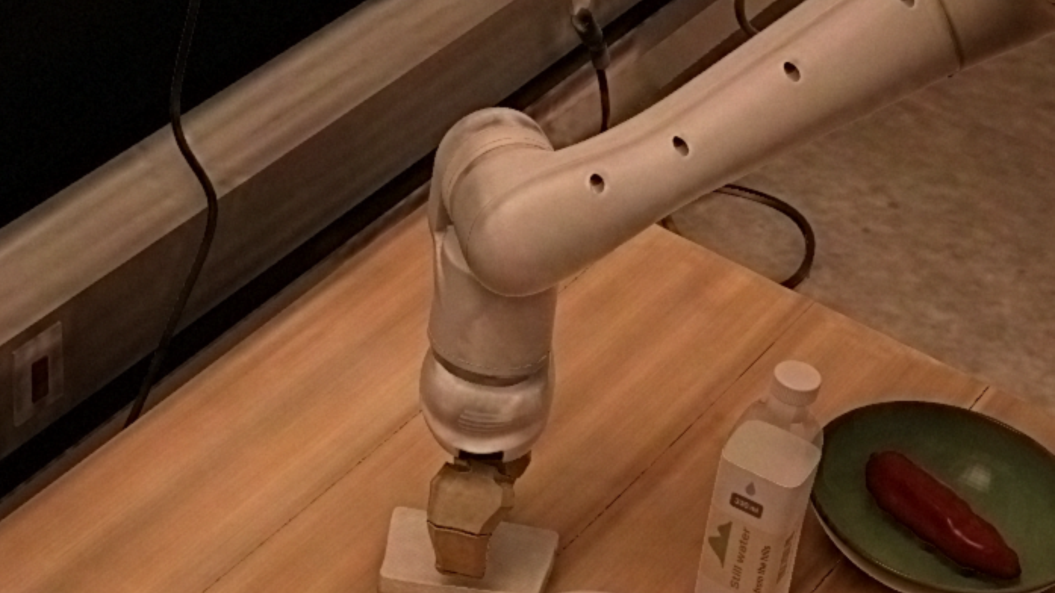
Can you estimate how long the red pepper is? Answer in m.
0.14 m
What's the minimum gripper opening that fits around the red pepper? Answer in m.
0.04 m
